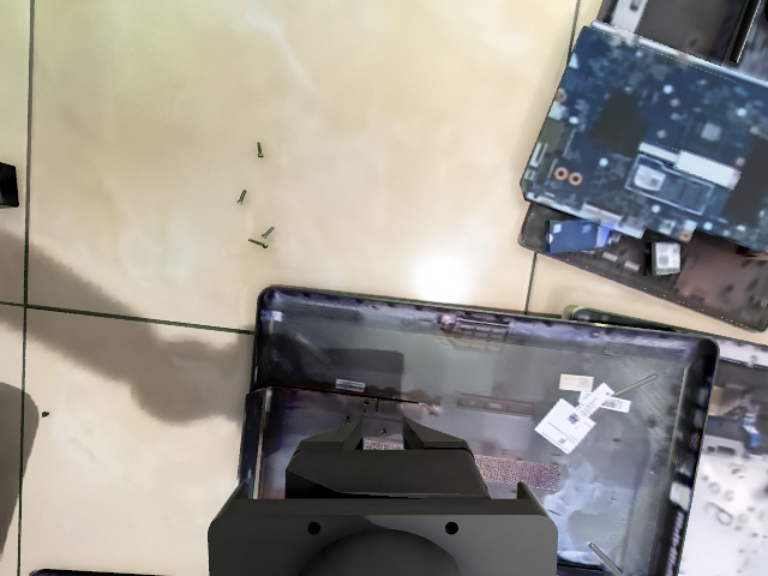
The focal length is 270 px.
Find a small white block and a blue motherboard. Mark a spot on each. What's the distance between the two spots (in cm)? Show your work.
Small white block: at (661, 263), depth ≈ 21.3 cm
Blue motherboard: at (645, 169), depth ≈ 20.3 cm
Difference across the image ≈ 7.2 cm
Depth difference = 21.3 − 20.3 = 1.0 cm
Straight-line distance = √(difference across the image² + depth difference²) = √(7.2² + 1.0²) = 7.3 cm
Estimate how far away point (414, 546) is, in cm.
7.6
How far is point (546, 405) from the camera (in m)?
0.216
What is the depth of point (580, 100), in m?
0.203
